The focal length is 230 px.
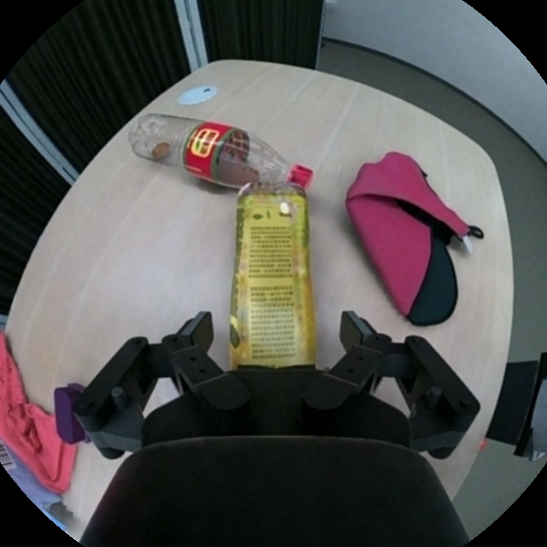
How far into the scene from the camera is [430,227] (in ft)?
0.676

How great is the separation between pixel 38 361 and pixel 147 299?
0.212 metres

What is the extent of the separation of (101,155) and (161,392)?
1.241ft

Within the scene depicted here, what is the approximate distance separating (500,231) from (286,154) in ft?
1.160

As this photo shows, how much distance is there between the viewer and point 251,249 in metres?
0.156

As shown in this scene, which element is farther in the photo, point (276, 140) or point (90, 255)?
point (276, 140)

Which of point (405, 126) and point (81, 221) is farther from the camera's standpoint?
point (405, 126)

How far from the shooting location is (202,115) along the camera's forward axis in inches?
11.50

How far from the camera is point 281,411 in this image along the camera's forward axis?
0.197 feet

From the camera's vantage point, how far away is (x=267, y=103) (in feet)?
0.982

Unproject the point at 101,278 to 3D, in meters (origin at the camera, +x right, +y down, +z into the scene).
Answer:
(-0.195, 0.005, 0.209)

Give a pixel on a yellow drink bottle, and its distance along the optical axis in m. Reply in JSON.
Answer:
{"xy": [290, 333], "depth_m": 0.137}

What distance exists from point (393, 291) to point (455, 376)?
13.5cm

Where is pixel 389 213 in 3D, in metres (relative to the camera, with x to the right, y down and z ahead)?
(0.114, -0.059, 0.201)

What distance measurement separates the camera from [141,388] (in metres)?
0.087

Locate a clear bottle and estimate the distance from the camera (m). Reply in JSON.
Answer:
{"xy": [237, 160], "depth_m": 0.188}

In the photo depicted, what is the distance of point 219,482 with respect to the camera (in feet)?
0.059

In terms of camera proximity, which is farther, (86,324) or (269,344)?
(86,324)

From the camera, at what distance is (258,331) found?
0.452ft
